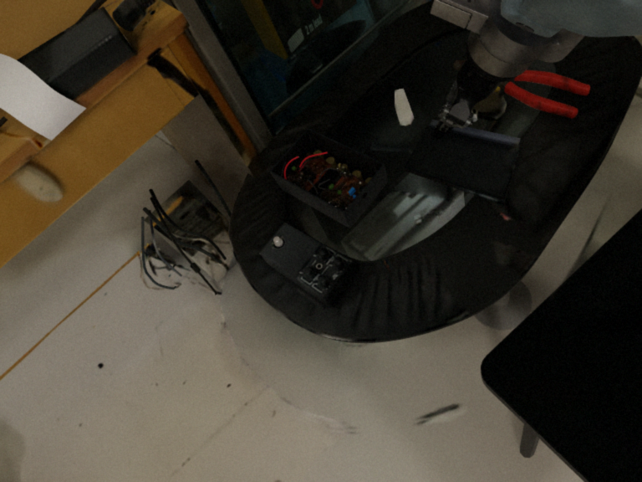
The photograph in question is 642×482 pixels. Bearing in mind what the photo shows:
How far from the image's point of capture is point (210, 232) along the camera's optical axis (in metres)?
1.22

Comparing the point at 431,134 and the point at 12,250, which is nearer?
the point at 12,250

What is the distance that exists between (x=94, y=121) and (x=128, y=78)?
0.06 metres

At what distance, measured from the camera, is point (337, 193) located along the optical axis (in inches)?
29.56

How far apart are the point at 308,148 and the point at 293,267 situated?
0.713 feet

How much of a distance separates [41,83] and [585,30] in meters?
0.51

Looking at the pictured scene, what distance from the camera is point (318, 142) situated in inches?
32.19

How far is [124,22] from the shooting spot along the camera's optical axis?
22.47 inches

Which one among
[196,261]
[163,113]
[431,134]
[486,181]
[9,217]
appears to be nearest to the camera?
[9,217]

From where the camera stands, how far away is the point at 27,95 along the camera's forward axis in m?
0.55

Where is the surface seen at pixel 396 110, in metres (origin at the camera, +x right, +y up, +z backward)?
(0.119, 0.204, -0.828)

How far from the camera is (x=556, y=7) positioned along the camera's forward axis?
1.229ft

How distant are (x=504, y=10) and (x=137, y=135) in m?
0.44

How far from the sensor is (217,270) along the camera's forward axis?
1306 mm

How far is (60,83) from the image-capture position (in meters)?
0.56

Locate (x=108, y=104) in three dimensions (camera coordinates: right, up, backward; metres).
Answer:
(-0.247, 0.159, -0.615)

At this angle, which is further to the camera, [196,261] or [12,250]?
[196,261]
